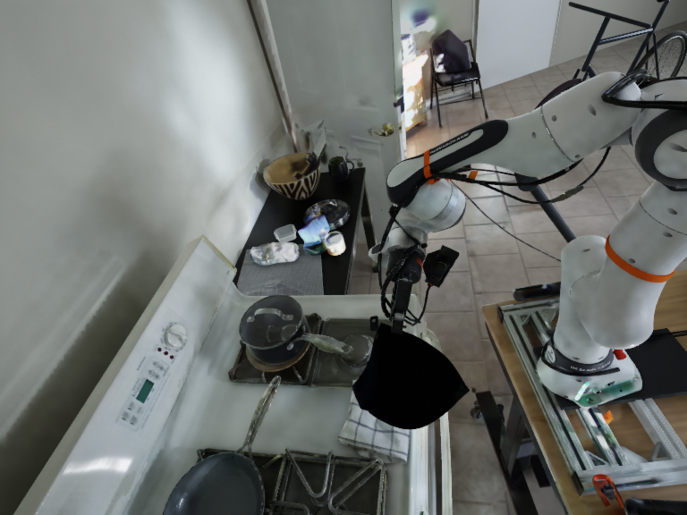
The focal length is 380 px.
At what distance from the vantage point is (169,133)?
1278 mm

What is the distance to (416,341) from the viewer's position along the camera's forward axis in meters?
0.749

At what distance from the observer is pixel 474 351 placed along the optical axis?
193.8 centimetres

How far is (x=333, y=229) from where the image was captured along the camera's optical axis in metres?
1.679

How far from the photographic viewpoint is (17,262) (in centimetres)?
79.1

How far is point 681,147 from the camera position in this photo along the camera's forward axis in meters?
0.487

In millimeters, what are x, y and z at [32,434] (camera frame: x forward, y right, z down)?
(803, -652, 370)

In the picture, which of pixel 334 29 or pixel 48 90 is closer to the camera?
pixel 48 90

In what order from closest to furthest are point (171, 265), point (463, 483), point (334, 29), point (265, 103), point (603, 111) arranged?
point (603, 111), point (171, 265), point (463, 483), point (334, 29), point (265, 103)

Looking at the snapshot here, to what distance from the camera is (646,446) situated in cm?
88.0

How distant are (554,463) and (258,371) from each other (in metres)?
0.760

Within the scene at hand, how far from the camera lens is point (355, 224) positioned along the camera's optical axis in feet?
5.498

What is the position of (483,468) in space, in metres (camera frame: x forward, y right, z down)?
(1.558, 0.570, 0.861)

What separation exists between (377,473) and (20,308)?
2.678ft

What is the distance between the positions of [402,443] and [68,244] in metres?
0.884

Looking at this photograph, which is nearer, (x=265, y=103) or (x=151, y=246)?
(x=151, y=246)

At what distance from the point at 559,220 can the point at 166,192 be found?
117.5cm
